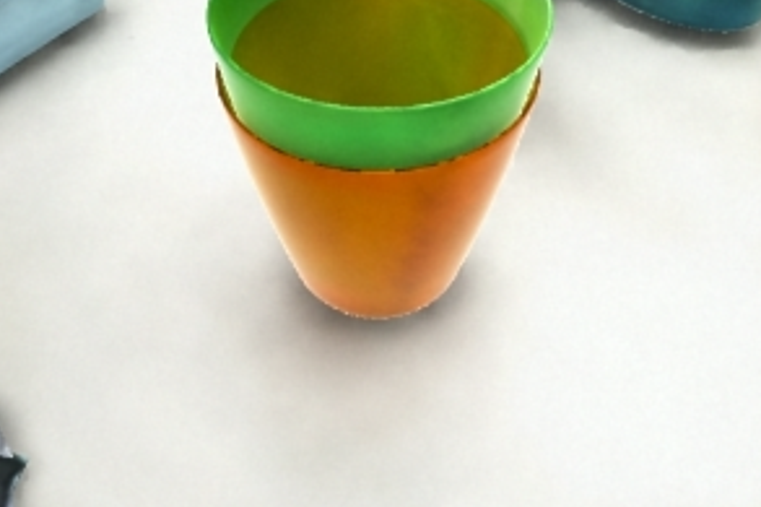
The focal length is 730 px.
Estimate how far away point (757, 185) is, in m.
0.27
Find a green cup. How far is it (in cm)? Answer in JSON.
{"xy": [299, 22], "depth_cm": 19.2}
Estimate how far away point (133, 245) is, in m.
0.22
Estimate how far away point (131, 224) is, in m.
0.23
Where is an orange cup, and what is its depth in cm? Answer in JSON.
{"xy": [385, 217], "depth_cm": 15.8}
